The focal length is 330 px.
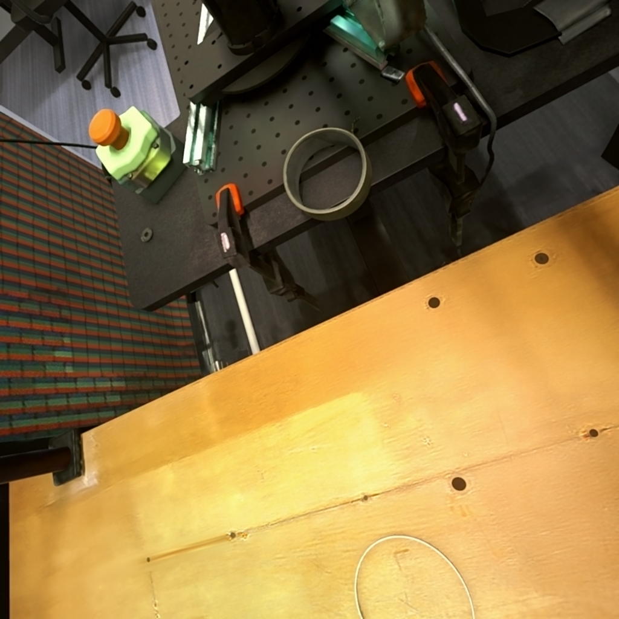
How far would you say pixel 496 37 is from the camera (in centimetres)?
30.0

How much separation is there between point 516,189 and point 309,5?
0.995m

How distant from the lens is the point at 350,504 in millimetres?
258

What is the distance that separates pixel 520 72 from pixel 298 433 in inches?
14.60

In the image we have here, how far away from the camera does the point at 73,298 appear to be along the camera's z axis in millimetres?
894

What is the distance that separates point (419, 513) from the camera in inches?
9.39

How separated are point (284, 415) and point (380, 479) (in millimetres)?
94

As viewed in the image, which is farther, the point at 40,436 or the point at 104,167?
the point at 40,436

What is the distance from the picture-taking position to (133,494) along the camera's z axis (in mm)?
341

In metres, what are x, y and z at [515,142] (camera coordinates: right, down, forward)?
(0.684, -0.553, 1.092)

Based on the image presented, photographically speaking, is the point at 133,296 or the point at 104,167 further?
the point at 104,167

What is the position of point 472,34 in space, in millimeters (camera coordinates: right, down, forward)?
(153, -258, 310)

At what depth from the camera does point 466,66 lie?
0.297 meters

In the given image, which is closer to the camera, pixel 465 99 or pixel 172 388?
pixel 465 99

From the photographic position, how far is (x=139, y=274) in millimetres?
428

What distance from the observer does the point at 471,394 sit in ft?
0.790

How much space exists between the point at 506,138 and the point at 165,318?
131.9 cm
